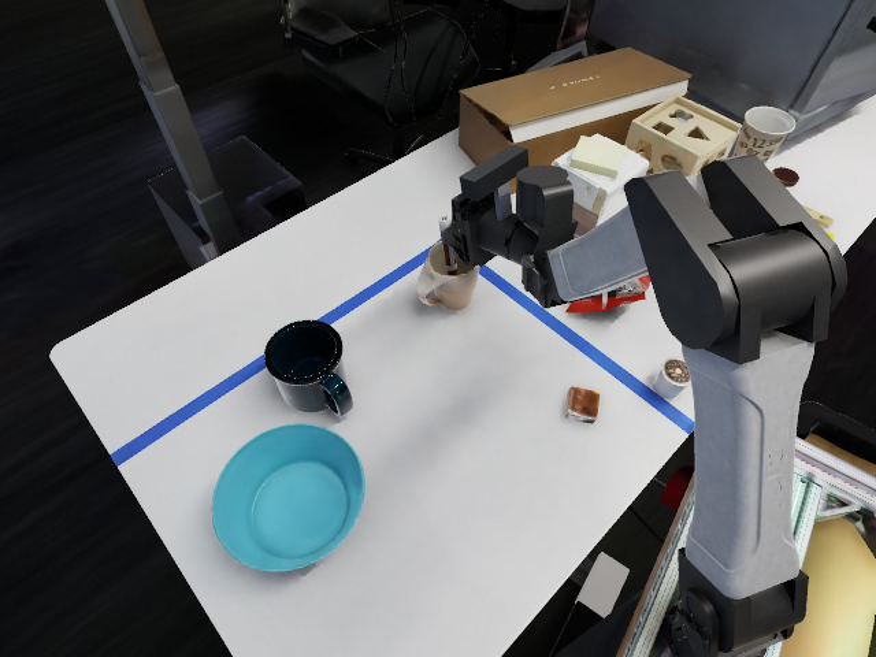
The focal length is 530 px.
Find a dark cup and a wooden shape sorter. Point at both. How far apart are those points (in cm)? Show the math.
Dark cup: at (294, 368), depth ≈ 79.2 cm
Wooden shape sorter: at (717, 137), depth ≈ 95.2 cm
Difference in the image plane ≈ 81.5 cm
Depth difference = 95.2 - 79.2 = 16.0 cm
Straight-line distance = √(difference in the image plane² + depth difference²) = √(81.5² + 16.0²) = 83.1 cm
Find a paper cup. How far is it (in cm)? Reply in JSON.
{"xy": [756, 133], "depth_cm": 101.8}
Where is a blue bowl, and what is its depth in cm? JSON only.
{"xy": [288, 474], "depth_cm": 70.0}
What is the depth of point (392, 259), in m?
0.946
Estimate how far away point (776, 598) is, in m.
0.408
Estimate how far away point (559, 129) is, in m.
0.979
